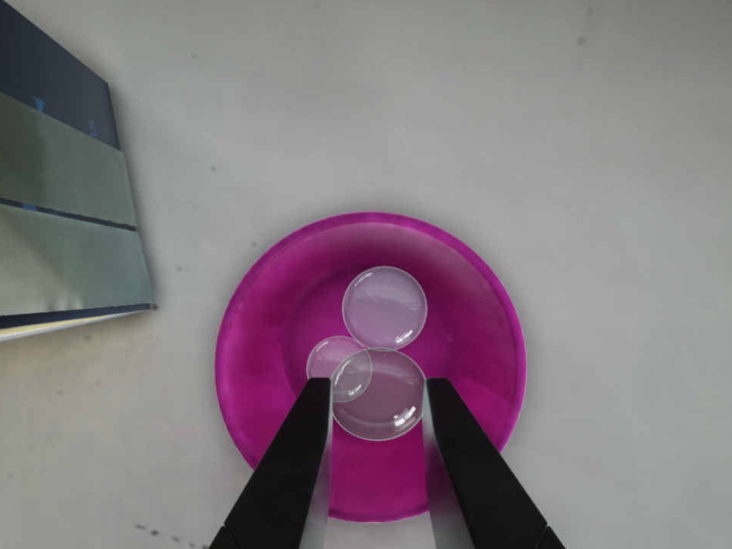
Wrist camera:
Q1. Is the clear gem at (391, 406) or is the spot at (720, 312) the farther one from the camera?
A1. the spot at (720, 312)

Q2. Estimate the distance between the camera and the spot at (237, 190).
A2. approximately 0.152 meters

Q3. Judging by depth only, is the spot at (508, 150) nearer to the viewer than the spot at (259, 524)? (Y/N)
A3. N

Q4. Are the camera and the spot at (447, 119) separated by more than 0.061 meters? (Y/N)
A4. Y

